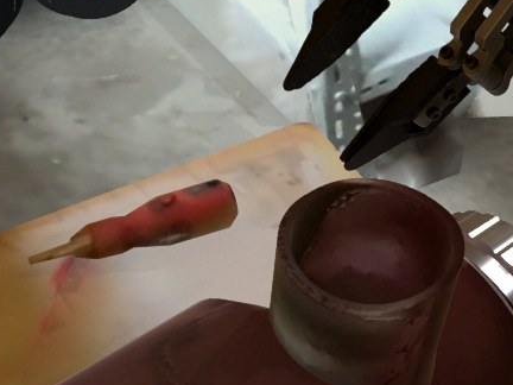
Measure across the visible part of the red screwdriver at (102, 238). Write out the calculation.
Physical size ~ 9.2 cm
Edge pixels: (28, 261), (236, 199)
Apparent size = sqrt((236 - 28)**2 + (261 - 199)**2) = 217 px
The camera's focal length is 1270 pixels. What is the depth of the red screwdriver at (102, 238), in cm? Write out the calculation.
Depth = focal length * physical size / apparent size = 1270 * 9.2 / 217 = 53.8 cm
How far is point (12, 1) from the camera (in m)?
1.707
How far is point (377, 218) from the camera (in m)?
0.290
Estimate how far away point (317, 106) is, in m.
1.576
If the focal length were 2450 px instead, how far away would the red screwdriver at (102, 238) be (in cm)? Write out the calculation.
Depth = focal length * physical size / apparent size = 2450 * 9.2 / 217 = 103.9 cm
